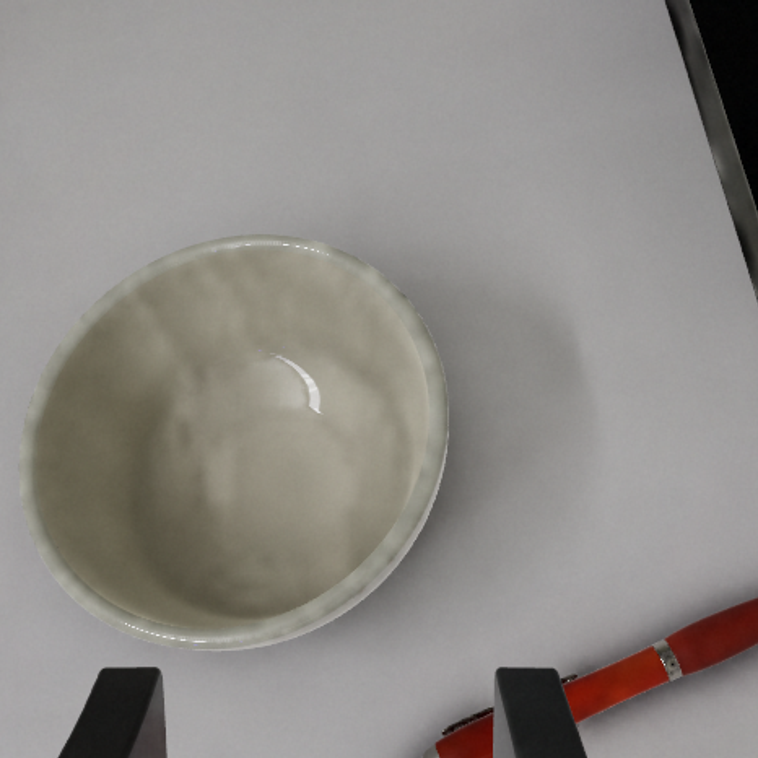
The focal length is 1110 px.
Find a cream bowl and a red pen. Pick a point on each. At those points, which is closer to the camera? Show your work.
Cream bowl: pixel (257, 379), depth: about 38.6 cm
Red pen: pixel (749, 625), depth: about 31.9 cm
Compare the depths: 31.9 < 38.6
Closer to the camera: red pen
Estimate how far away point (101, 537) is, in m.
0.348
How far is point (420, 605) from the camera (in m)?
0.355
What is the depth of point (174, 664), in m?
0.363
